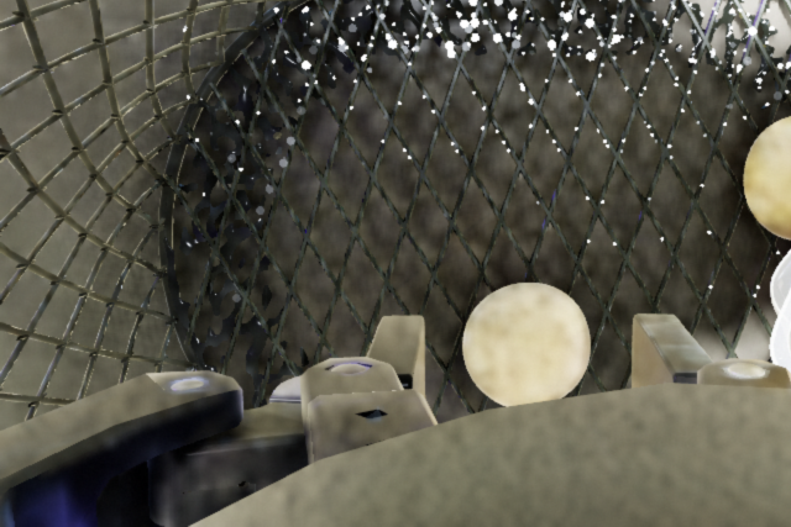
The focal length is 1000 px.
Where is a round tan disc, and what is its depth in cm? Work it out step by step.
Position in the image: (551, 340)
Edge pixels: (463, 352), (589, 333)
Size in pixels = √((589 − 463)² + (352 − 333)²) = 127 px
True size ≈ 2.4 cm
Distance = focal length × true size ÷ size in pixels = 1000 × 2.4 ÷ 127 = 18.9 cm
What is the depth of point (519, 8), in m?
0.19
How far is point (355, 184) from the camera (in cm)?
19.2
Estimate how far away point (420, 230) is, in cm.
19.4
